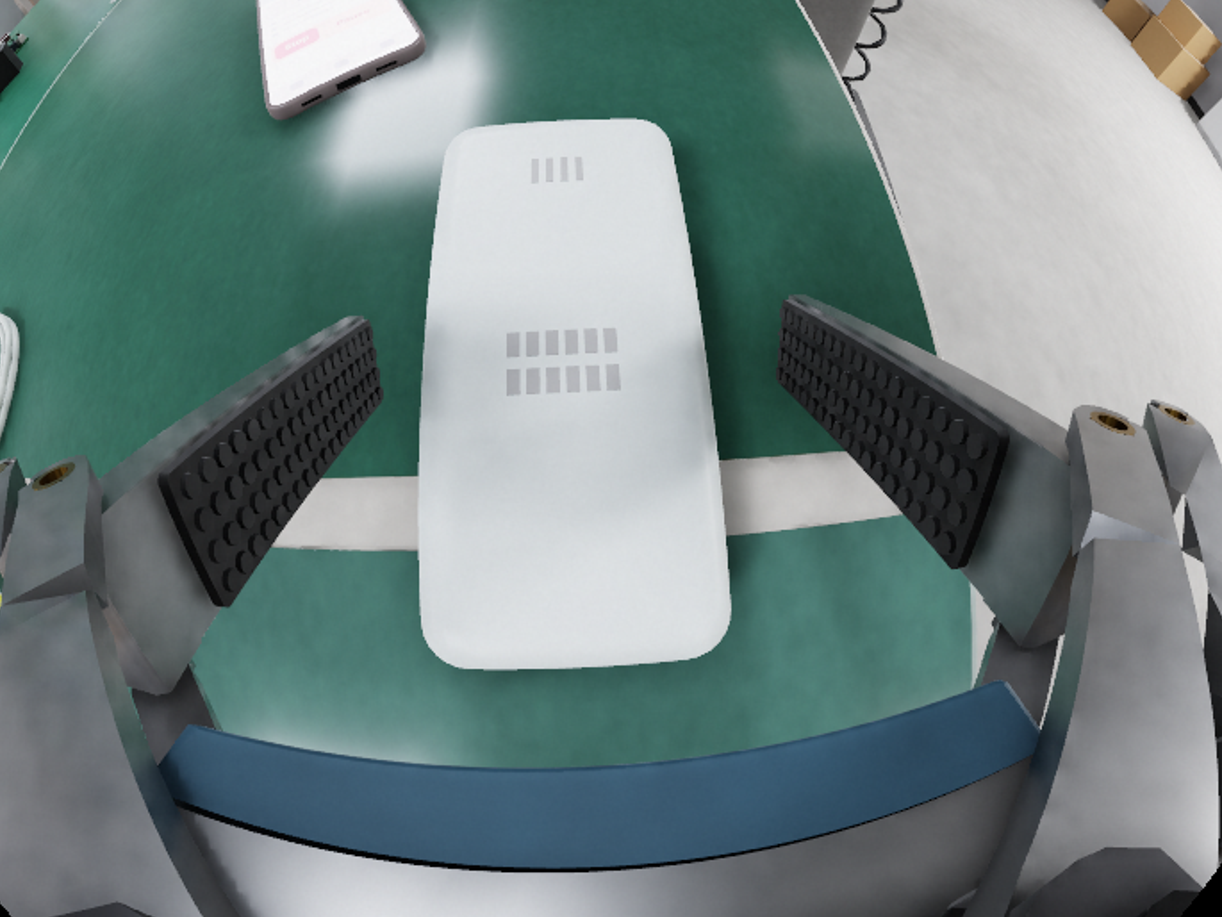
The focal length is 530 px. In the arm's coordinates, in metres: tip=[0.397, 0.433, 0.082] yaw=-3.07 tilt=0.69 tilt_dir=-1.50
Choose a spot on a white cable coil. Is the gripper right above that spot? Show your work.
White cable coil: pixel (4, 379)
Spot straight below the gripper: (577, 355)
Offset right in the image ≈ -0.281 m
Offset up in the image ≈ 0.015 m, after correcting for the viewing angle (in raw pixels, the point is below the landing spot)
Image right, in the arm's axes = (cos(yaw), sin(yaw)) = (cos(-3.07), sin(-3.07)) = (-0.997, -0.072)
Image up, in the arm's axes = (-sin(yaw), cos(yaw)) = (0.072, -0.997)
Move = offset right × image right + offset up × image up = -0.281 × (-0.997, -0.072) + 0.015 × (0.072, -0.997) = (0.281, 0.005) m
Target = tip + move = (0.397, 0.433) + (0.281, 0.005) = (0.678, 0.438) m
Distance to move = √(0.281² + 0.005²) = 0.281 m
Lined up (within 0.02 m)? 0.281 ≥ 0.02, so no
